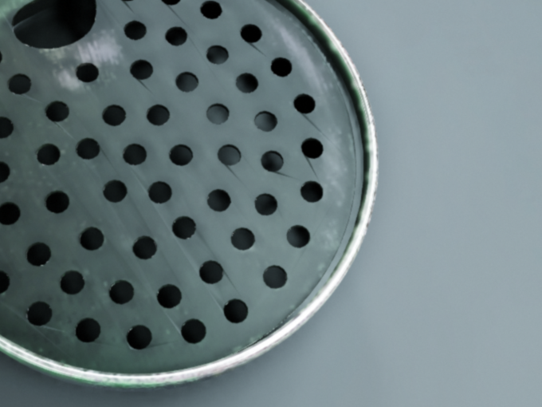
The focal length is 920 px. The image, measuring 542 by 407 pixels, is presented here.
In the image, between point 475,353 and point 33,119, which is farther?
point 475,353

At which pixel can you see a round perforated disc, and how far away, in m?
[336, 187], 0.173 m

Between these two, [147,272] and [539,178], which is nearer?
[147,272]

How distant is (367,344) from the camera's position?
7.86 inches

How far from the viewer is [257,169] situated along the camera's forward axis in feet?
0.564

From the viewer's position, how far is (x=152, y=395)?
18.9 cm

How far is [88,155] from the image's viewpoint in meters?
0.182

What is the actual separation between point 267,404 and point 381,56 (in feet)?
0.290

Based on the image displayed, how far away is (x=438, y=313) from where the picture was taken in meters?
0.204

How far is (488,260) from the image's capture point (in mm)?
210

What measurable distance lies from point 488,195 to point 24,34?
0.110 m

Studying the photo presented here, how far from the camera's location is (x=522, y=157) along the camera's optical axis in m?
0.221

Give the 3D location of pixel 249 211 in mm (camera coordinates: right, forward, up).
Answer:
(-4, 169, -1)

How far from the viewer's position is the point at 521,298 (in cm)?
20.8

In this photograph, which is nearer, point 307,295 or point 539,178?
point 307,295

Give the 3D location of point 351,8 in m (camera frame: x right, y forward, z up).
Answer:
(0.020, 0.228, 0.048)

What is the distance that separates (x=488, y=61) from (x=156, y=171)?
3.92 inches
